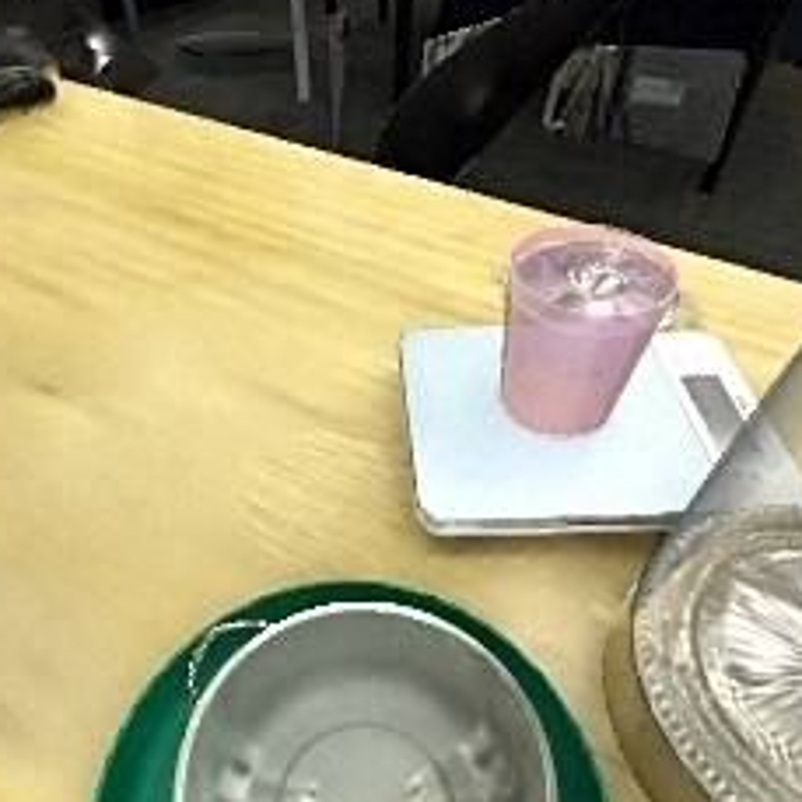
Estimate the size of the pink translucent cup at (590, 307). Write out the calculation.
Physical size ≈ 10.4 cm
Endpoints: (583, 436), (595, 224)
Apparent size = sqrt((595 - 583)^2 + (436 - 224)^2) = 212 px
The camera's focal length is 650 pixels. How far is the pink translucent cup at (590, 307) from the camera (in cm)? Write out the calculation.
Distance = focal length * physical size / apparent size = 650 * 10.4 / 212 = 31.9 cm
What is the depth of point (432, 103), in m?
0.79
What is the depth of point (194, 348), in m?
0.44
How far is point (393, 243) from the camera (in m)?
0.52
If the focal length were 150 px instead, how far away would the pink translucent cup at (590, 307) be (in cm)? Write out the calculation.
Distance = focal length * physical size / apparent size = 150 * 10.4 / 212 = 7.4 cm
